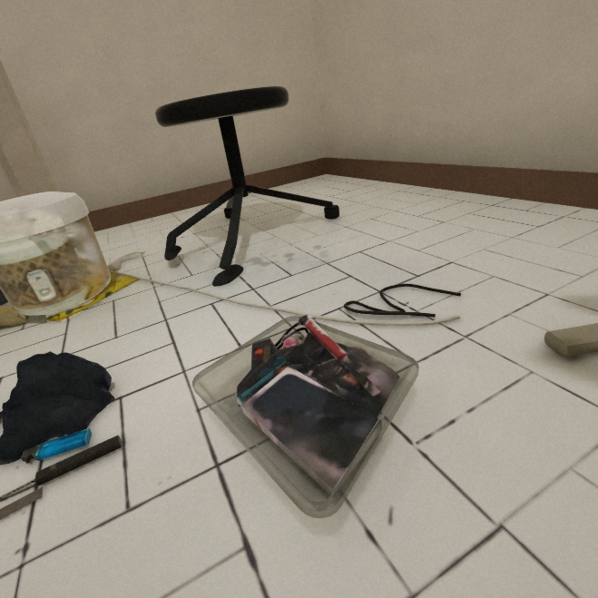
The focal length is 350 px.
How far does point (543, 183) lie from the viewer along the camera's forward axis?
1.030 m

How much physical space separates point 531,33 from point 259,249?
0.919 m

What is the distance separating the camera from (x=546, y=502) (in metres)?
0.329

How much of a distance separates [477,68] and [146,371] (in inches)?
49.59

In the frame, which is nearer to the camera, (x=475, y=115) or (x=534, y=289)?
(x=534, y=289)

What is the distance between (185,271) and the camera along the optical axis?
0.952 meters

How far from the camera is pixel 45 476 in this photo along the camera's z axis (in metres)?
0.403

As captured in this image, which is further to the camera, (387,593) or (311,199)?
(311,199)

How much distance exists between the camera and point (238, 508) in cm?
35.5

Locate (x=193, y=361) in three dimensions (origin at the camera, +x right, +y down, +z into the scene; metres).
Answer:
(-0.179, 0.105, 0.583)

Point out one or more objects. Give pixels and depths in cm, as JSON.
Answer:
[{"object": "seat", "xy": [242, 101], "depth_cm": 83.0}, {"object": "grey-brown blade", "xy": [8, 509], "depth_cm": 38.1}, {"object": "white table", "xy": [12, 138], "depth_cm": 99.8}, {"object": "round white-lidded container", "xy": [55, 251], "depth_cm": 73.1}, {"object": "black rag", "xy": [56, 410], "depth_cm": 46.4}]

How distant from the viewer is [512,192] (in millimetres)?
1115

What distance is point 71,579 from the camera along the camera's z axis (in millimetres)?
315

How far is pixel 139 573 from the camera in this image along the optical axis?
314 millimetres

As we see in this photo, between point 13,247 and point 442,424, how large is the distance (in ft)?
2.752

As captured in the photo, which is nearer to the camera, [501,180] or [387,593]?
[387,593]

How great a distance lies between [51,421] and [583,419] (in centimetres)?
65.3

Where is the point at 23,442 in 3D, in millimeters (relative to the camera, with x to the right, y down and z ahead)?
(-365, 189, 449)
